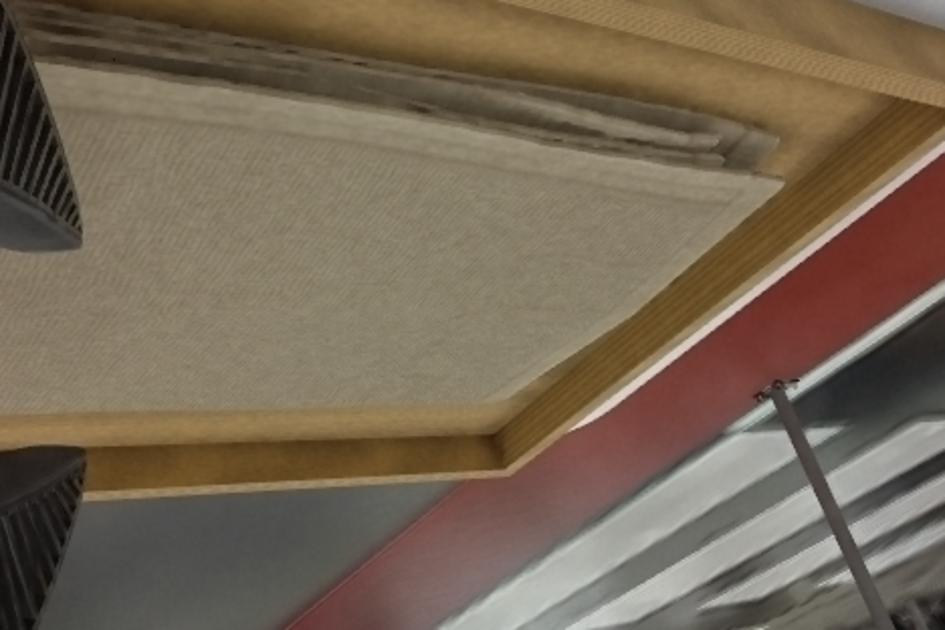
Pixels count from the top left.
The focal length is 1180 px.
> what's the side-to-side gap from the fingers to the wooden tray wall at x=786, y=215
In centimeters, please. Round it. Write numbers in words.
fifteen centimetres right
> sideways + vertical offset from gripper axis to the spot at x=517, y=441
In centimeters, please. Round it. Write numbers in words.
six centimetres right; four centimetres down
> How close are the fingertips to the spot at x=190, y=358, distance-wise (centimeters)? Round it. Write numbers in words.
fifteen centimetres
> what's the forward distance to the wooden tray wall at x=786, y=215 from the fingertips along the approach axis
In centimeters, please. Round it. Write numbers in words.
twenty-two centimetres
